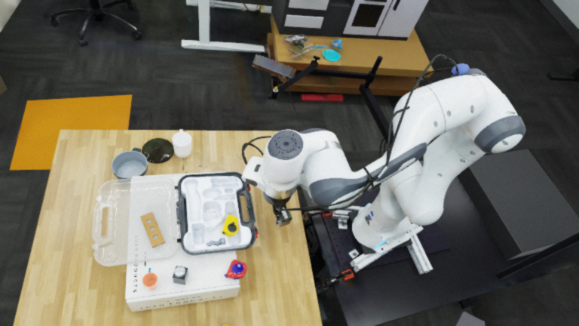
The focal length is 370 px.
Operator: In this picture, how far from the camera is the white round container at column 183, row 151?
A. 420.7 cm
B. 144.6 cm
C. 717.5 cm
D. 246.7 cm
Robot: B
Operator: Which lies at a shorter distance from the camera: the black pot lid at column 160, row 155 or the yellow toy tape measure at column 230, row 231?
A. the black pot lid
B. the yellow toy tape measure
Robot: B
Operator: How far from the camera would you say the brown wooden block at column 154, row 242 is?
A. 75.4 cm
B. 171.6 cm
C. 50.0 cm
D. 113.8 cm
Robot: D
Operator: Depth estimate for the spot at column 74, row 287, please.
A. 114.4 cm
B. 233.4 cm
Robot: A
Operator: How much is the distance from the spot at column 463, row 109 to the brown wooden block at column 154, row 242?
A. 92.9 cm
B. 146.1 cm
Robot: A
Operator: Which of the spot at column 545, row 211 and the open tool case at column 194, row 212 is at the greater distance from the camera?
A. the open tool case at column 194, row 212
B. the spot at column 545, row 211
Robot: B
